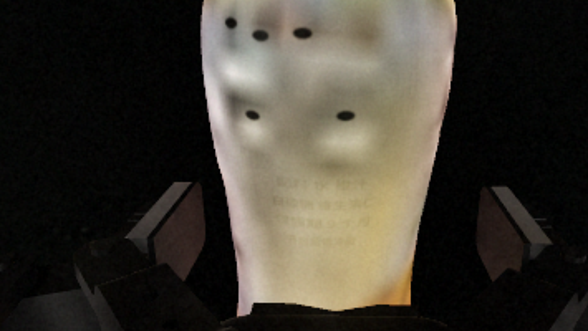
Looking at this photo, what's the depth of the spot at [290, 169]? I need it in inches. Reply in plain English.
Looking through the camera, the spot at [290, 169] is about 4.5 in away.

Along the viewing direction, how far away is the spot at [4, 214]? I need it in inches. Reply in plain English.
The estimated depth of the spot at [4, 214] from the camera is 8.1 in.

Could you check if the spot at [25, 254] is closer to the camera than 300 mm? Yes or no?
Yes.

